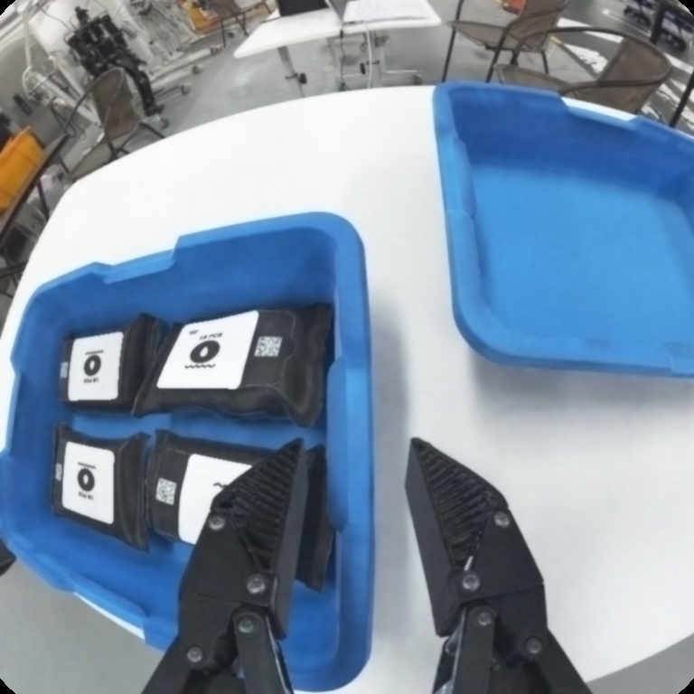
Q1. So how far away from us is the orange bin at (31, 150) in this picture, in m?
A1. 0.649m

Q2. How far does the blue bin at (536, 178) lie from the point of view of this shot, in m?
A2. 0.242m

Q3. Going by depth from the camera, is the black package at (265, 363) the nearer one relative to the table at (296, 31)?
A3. Yes

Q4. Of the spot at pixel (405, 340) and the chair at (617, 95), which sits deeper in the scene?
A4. The chair at (617, 95)

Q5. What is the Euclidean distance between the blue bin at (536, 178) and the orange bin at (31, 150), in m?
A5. 1.494m

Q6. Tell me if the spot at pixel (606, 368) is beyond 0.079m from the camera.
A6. Yes

